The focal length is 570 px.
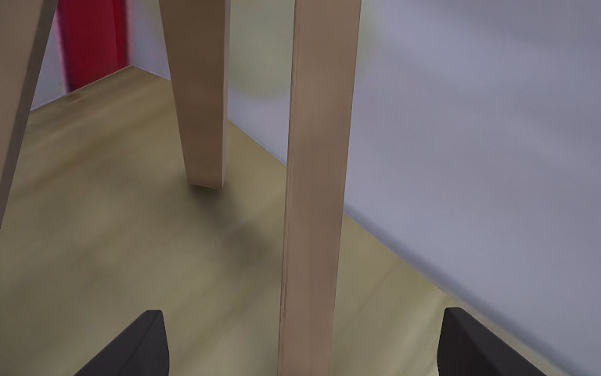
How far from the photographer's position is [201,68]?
218mm

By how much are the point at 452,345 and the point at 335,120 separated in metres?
0.084

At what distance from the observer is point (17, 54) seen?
6.36 inches

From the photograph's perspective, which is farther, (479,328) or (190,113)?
(190,113)

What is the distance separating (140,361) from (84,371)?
1.1 centimetres

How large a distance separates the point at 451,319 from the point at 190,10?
0.435 feet

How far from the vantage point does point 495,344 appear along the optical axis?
8.9cm

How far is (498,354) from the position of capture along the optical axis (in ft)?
0.279

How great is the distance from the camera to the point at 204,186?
0.351 metres

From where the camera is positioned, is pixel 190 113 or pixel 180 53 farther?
pixel 190 113

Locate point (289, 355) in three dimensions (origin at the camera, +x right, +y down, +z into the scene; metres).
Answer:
(-0.004, 0.057, 0.196)

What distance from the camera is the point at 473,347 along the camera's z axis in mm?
89

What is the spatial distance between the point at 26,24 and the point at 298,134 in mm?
82

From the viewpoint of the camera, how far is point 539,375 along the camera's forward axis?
79mm

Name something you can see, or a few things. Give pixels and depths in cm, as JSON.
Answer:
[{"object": "light wooden easel stand", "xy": [320, 240], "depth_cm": 18.1}]

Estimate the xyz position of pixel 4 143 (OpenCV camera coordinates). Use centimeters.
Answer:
(-8.9, -1.3, 17.1)

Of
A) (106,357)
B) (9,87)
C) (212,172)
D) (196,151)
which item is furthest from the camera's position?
(212,172)

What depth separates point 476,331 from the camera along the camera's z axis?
0.093 m
